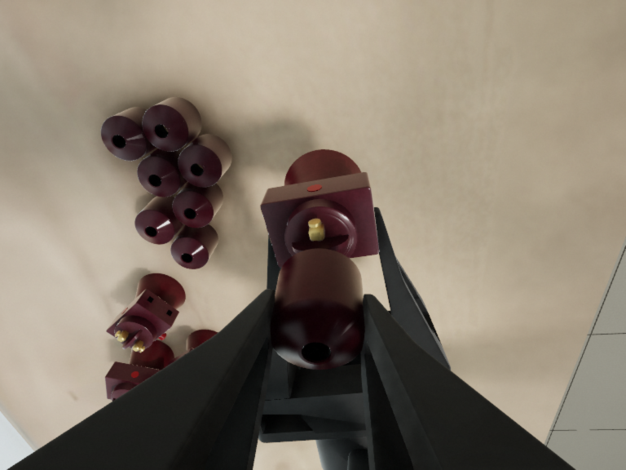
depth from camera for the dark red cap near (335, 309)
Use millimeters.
99 mm.
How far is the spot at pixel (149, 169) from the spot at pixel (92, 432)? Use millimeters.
214 mm.
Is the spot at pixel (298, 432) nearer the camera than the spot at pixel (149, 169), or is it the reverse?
The spot at pixel (298, 432).
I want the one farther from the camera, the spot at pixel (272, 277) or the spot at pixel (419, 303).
The spot at pixel (419, 303).
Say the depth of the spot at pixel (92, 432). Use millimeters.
48 mm.
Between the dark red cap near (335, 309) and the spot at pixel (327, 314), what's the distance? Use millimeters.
3 mm.
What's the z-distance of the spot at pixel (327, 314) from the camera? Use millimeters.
99 mm.
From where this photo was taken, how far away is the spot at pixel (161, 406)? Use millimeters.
53 mm.
